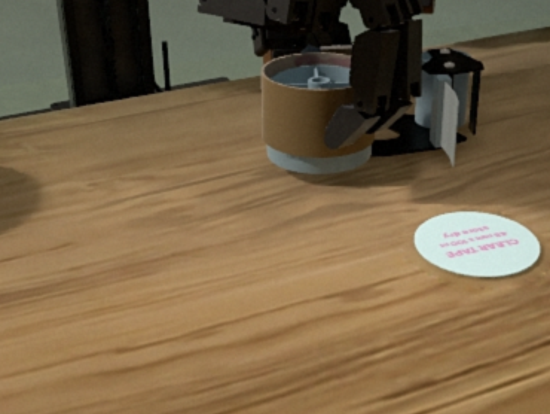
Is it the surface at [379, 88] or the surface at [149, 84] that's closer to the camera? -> The surface at [379, 88].
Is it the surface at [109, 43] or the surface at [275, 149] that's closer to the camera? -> The surface at [275, 149].
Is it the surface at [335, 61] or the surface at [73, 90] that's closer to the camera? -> The surface at [335, 61].
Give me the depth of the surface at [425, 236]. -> 58.0 cm.
